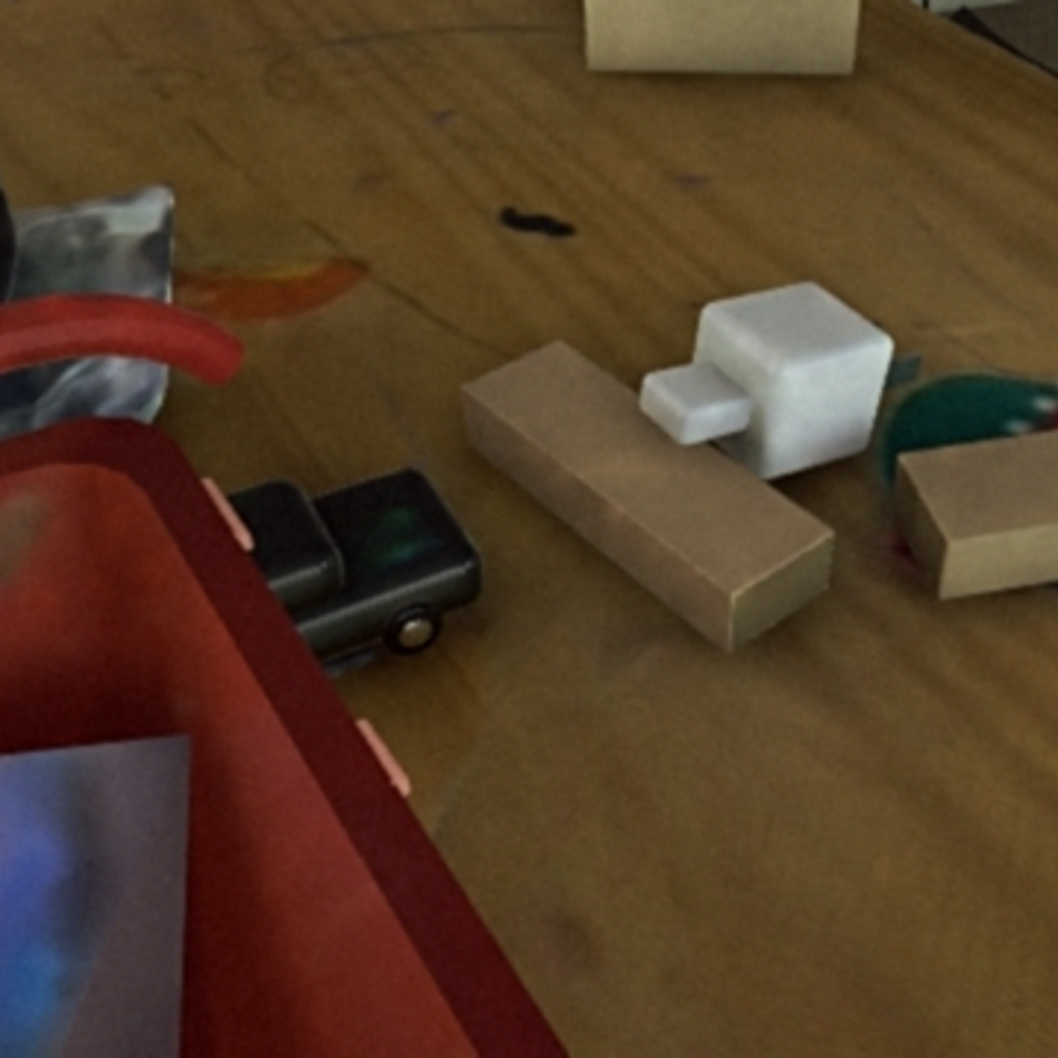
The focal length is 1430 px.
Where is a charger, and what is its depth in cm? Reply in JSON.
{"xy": [815, 377], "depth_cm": 25.4}
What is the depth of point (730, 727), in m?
0.227
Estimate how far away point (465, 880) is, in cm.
20.7
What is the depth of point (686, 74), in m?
0.405
